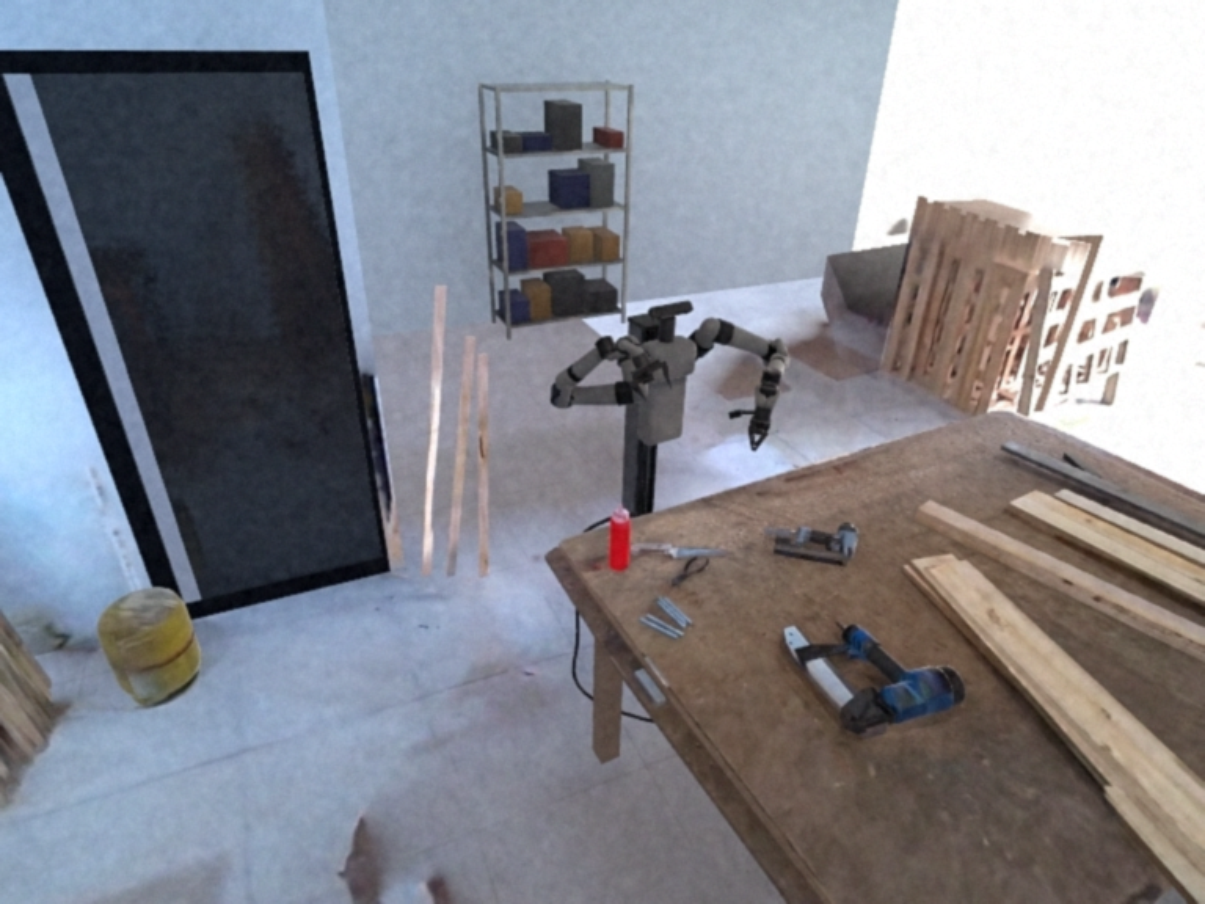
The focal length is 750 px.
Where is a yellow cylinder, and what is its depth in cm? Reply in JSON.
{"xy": [148, 634], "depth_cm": 259.6}
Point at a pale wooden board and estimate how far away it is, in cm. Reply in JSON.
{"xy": [1183, 633], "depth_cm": 188.8}
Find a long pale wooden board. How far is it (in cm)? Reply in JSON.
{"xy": [1001, 625], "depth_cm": 187.0}
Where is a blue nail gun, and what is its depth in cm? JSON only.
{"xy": [937, 694], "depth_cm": 165.1}
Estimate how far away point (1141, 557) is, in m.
2.154
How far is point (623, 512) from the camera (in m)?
2.053
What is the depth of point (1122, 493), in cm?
243.7
